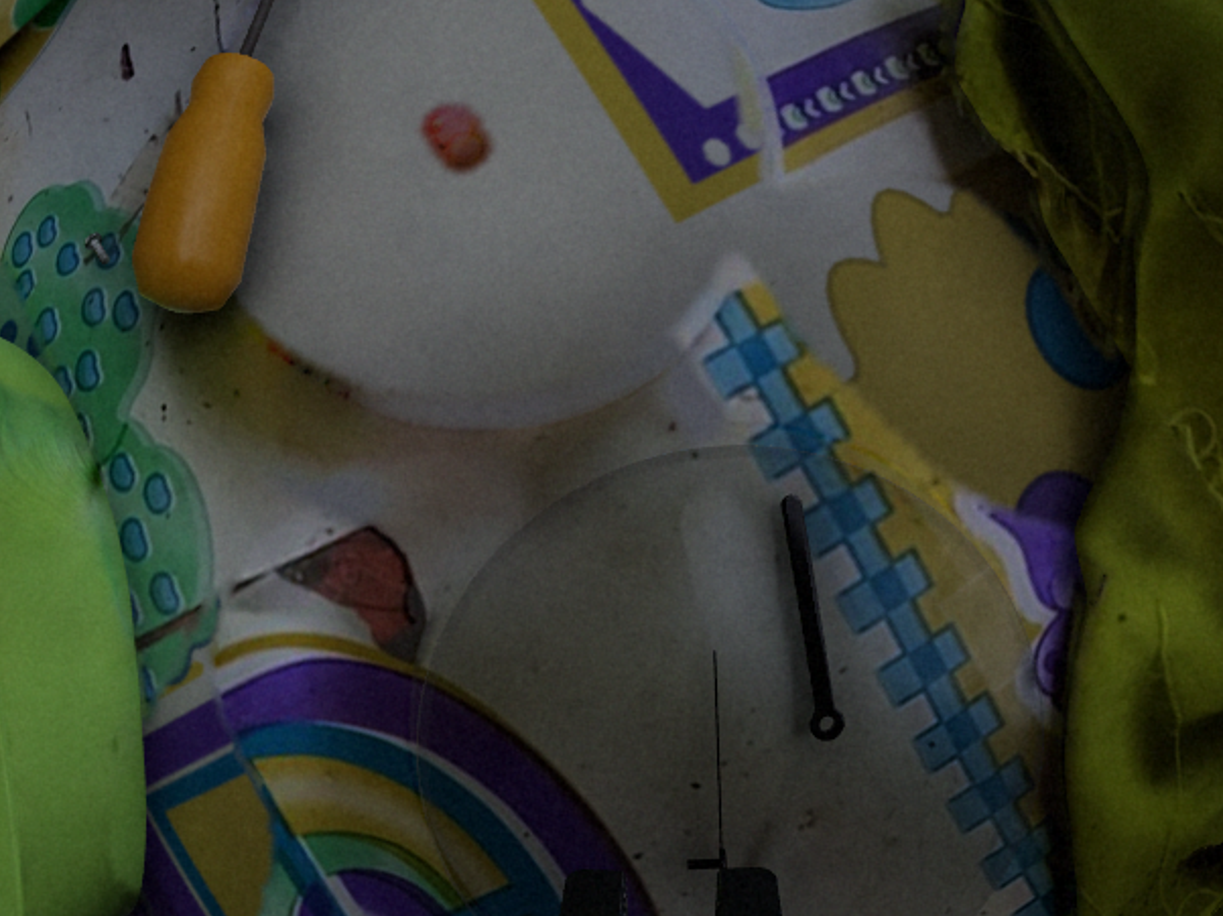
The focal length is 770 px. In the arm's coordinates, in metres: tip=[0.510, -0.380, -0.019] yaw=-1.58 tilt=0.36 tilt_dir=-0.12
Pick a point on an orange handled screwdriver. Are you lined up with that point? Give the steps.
Orange handled screwdriver: at (194, 230)
Going straight down, the gripper lands at: (665, 818)
Offset right in the picture ≈ -0.091 m
Offset up in the picture ≈ 0.108 m
Picture right, in the arm's axes = (cos(yaw), sin(yaw)) = (cos(-1.58), sin(-1.58)) = (-0.009, -1.000)
Picture up, in the arm's axes = (-sin(yaw), cos(yaw)) = (1.000, -0.009)
Move = offset right × picture right + offset up × picture up = -0.091 × (-0.009, -1.000) + 0.108 × (1.000, -0.009) = (0.109, 0.090) m
Goal = tip + move = (0.510, -0.380) + (0.109, 0.090) = (0.619, -0.290) m
Length of the move = √(0.109² + 0.090²) = 0.141 m
Lined up (within 0.02 m)? 0.141 ≥ 0.02, so no
